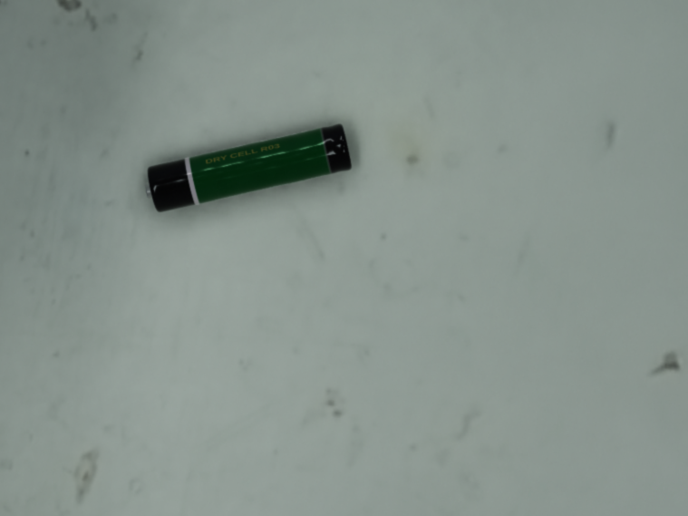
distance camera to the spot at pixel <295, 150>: 575 mm
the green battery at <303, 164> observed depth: 576 mm
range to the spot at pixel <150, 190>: 576 mm
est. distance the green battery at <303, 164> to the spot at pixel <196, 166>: 23 mm
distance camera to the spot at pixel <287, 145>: 576 mm
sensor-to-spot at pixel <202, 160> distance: 577 mm
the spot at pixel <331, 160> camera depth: 576 mm
